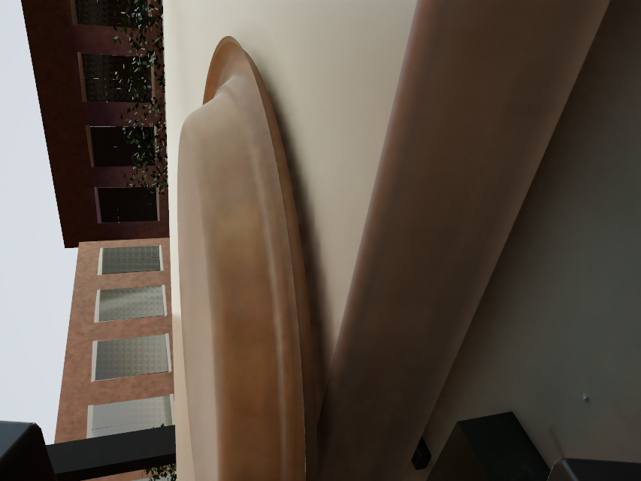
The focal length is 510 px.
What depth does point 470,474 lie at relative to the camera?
1.125 meters

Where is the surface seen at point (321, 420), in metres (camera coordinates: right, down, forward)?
(0.000, 0.042, 0.120)

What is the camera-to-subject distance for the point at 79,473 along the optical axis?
144.3cm

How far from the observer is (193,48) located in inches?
14.31

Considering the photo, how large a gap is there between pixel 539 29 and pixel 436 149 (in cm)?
2.2

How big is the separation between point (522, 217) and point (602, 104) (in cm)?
29.5

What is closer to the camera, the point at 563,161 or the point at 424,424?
the point at 424,424

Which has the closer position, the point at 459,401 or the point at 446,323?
the point at 446,323

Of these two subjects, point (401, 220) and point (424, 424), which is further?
point (424, 424)

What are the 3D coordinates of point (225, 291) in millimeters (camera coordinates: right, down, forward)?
(-25, 13, 134)

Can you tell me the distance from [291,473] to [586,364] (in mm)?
1027

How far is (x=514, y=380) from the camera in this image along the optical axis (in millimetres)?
1198

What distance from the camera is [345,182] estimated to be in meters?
0.097

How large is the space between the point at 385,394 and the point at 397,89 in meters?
0.072

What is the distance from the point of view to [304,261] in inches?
4.96

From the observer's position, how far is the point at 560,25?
74mm

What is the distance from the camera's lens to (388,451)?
0.442 feet
